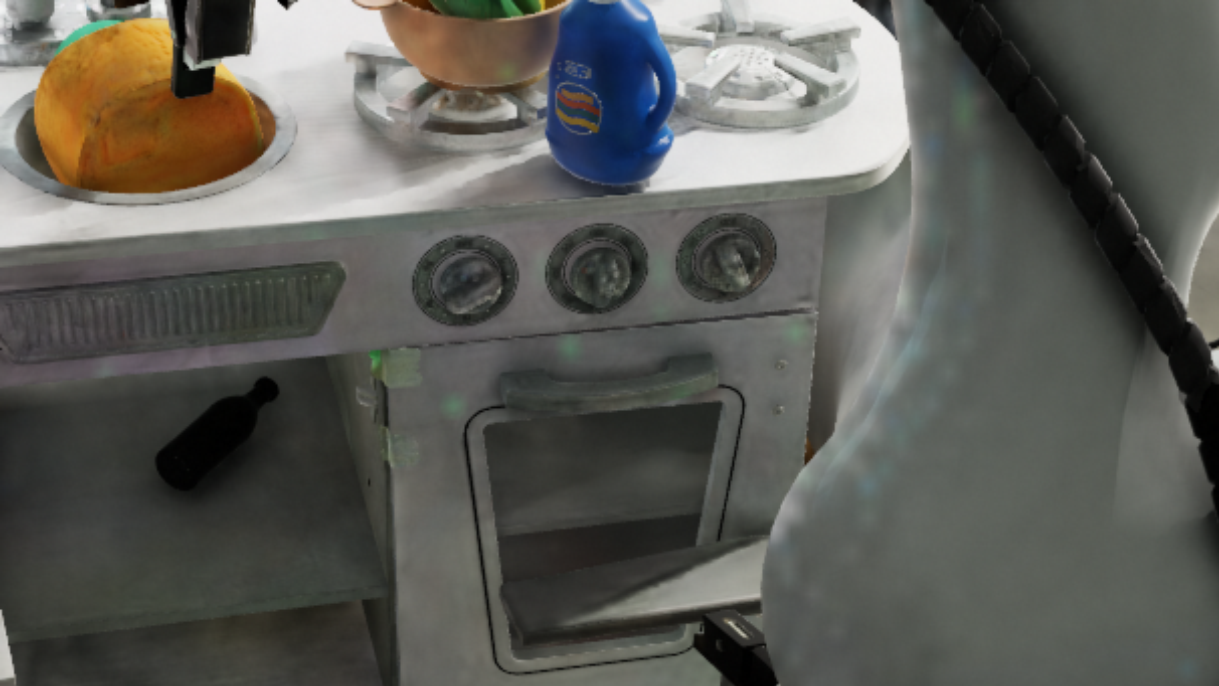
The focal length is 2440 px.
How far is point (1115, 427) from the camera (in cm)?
63.1
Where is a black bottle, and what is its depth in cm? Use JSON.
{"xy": [190, 453], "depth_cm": 152.8}
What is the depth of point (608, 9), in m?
1.291
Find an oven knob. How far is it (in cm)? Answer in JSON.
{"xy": [473, 276], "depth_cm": 134.5}
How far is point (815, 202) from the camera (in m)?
1.388
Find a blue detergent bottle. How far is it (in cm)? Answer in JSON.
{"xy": [604, 137], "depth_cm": 132.3}
